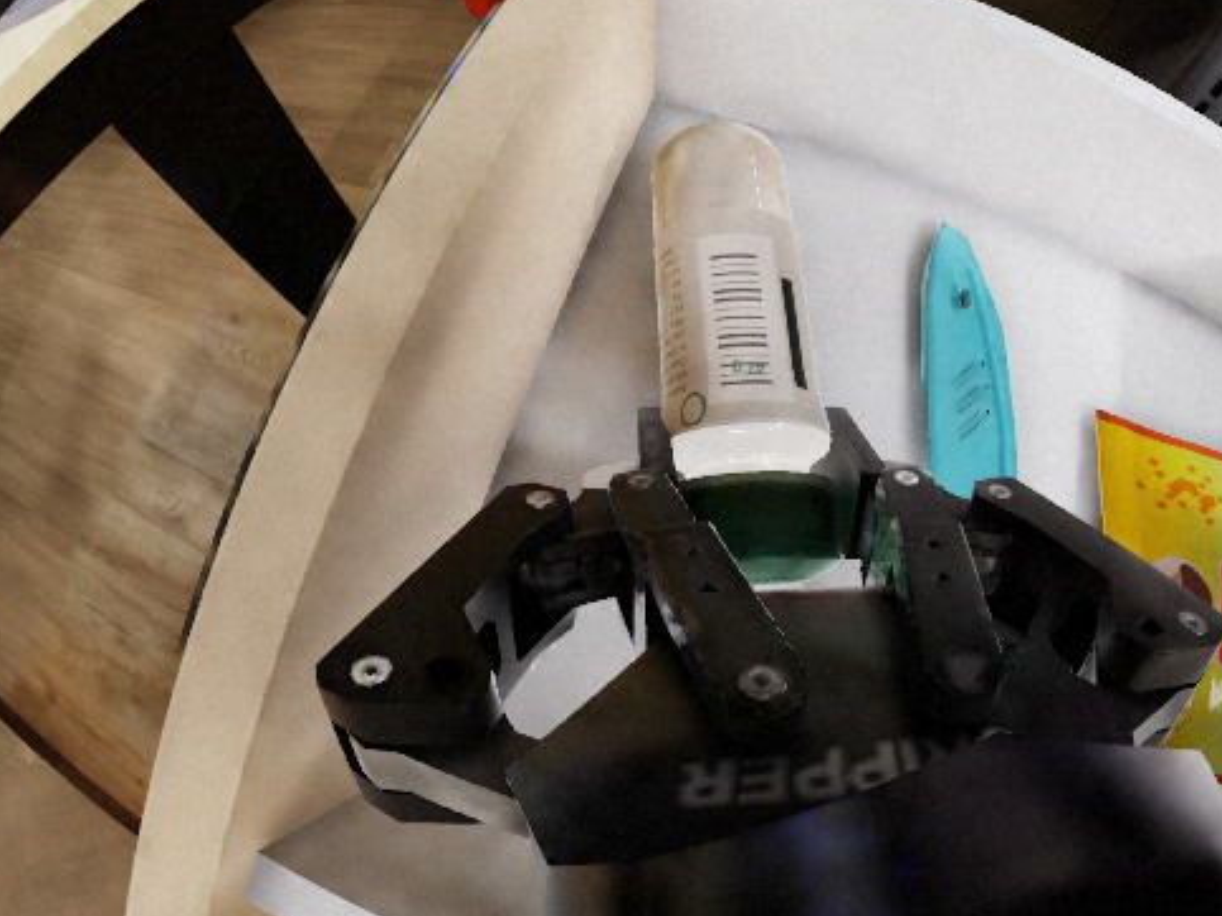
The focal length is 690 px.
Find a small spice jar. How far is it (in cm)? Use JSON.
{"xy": [714, 175], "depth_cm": 16.0}
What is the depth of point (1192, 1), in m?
0.152
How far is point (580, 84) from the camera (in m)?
0.147
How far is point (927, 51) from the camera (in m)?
0.162
